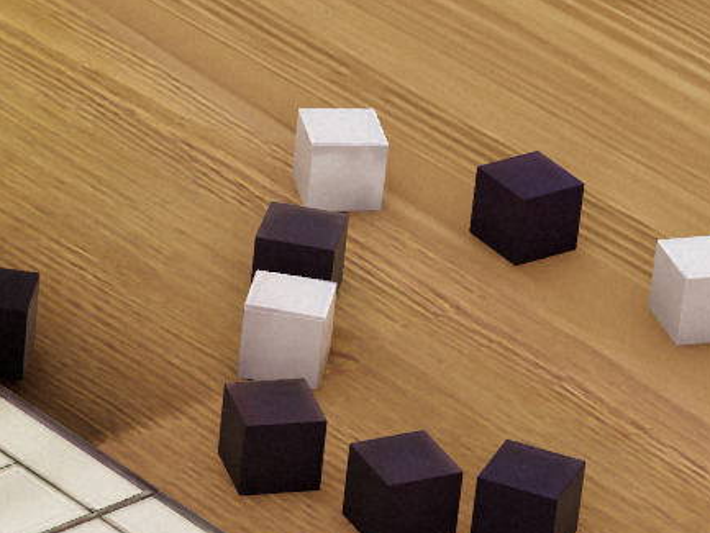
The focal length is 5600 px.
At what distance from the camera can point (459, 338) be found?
2.454 ft

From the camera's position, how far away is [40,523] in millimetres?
667

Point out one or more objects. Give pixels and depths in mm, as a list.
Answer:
- white cube (705, 305): 750 mm

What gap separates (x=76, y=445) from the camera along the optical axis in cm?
68.4

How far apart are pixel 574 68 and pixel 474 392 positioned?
0.099m

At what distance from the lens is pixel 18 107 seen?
79.4cm

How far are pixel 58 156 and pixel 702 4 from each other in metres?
0.115

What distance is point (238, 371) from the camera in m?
0.733

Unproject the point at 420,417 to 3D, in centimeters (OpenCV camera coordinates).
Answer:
(0.9, 2.0, 72.9)

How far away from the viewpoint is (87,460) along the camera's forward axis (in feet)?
2.234

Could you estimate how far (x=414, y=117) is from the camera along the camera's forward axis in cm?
80.3

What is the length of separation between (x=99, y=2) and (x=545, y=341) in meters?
0.110

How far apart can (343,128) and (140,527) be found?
0.120 m

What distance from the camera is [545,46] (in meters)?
0.827

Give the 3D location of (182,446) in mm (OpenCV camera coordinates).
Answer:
(-22, 23, 717)
